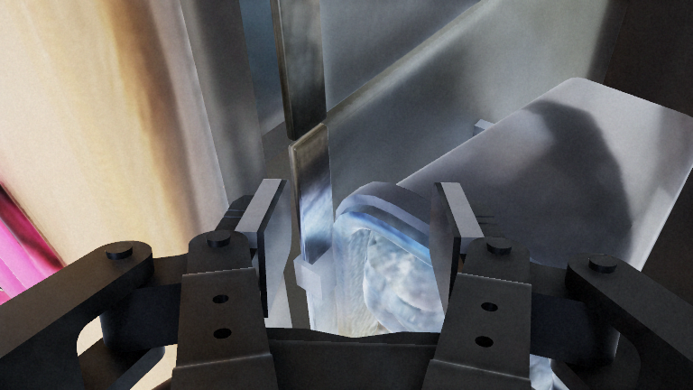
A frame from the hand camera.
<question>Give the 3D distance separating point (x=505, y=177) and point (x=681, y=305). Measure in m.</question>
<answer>0.182 m.</answer>
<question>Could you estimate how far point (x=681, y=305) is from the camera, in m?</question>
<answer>0.095 m.</answer>
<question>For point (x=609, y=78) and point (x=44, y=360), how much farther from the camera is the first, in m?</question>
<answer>0.734 m.</answer>
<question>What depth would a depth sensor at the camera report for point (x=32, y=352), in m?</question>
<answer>0.086 m.</answer>
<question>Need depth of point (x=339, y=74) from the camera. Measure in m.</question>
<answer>0.247 m.</answer>
